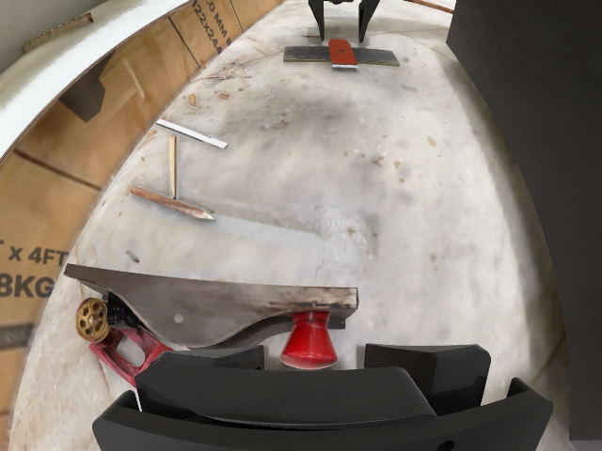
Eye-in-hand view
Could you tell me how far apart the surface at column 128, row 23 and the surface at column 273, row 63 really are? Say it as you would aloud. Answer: Two hundred five millimetres
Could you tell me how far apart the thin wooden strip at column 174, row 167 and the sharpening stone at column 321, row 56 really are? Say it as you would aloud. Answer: Two hundred fifty-seven millimetres
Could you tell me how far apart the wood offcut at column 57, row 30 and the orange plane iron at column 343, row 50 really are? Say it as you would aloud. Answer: Five hundred thirty millimetres
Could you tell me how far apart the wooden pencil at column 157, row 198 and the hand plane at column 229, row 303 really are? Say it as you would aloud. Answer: One hundred thirty-seven millimetres
